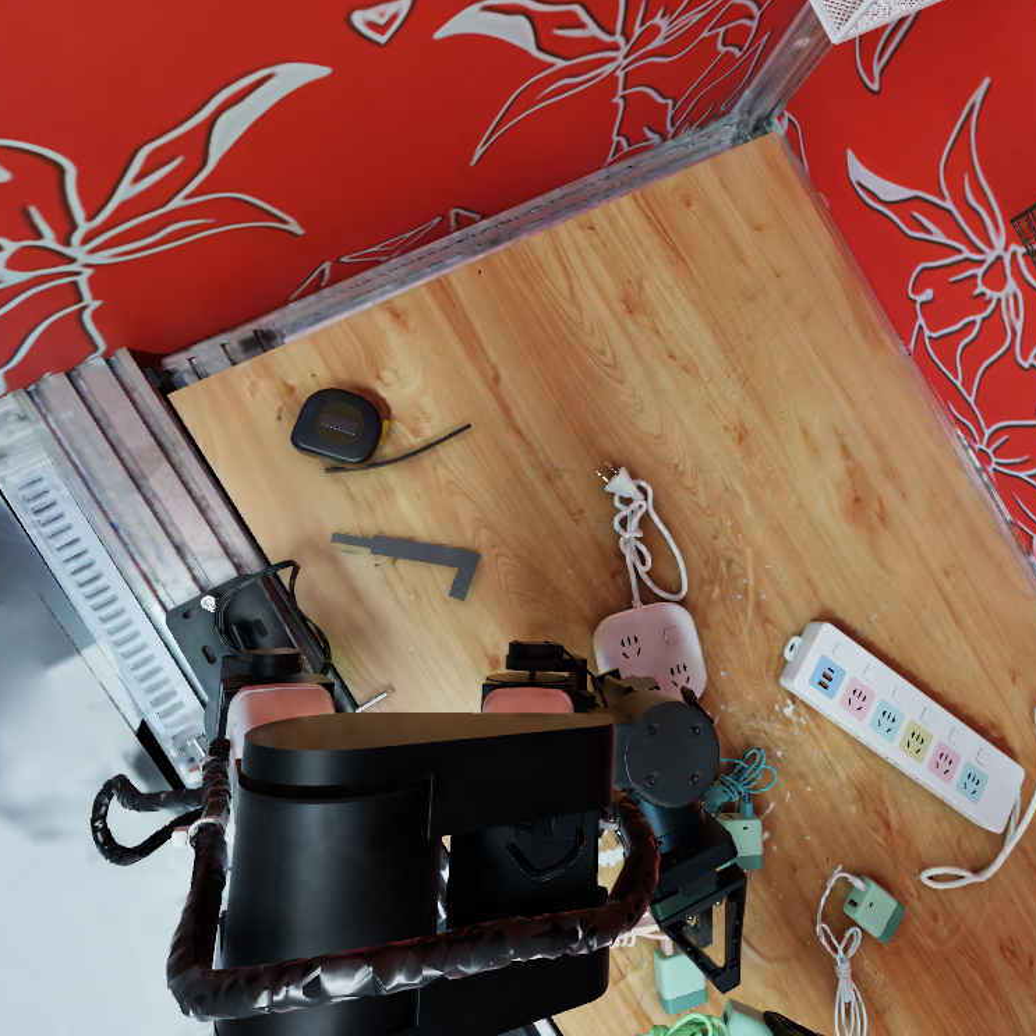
which is nearer, the white power strip near (887, 707) or the white wire basket near (904, 0)
Answer:
white wire basket
Say the depth of the black tape measure. [cm] Digits only.
Answer:
55.4
Grasp planning: width of the white power strip near (887, 707) in cm? Digits only.
Answer:
8.1
What is the depth value of the white power socket near (636, 635) in cm? Digits only.
Answer:
61.2
How long is the white power strip near (887, 707) from one end to the other in cm? Digits only.
Answer:
31.1
